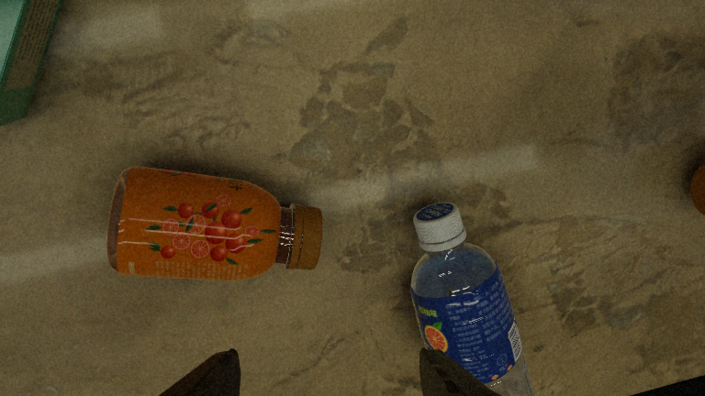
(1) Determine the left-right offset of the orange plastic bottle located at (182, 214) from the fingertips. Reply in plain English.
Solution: Compared with the fingertips, the orange plastic bottle located at (182, 214) sits off to the side by 7.9 centimeters to the left.
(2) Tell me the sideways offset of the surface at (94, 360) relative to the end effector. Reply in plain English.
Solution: With respect to the gripper tips, the lateral displacement of the surface at (94, 360) is 16.7 centimeters to the left.
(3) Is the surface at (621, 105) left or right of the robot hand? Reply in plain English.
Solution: The surface at (621, 105) lies to the gripper's right.
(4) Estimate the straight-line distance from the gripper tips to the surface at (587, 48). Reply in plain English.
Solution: Straight-line range from the fingertips to the surface at (587, 48): 30.5 centimeters.
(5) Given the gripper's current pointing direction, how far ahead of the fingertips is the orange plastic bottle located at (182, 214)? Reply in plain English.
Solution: Depth-wise, along the approach, the orange plastic bottle located at (182, 214) lies in front of the fingers by 13.5 centimeters.
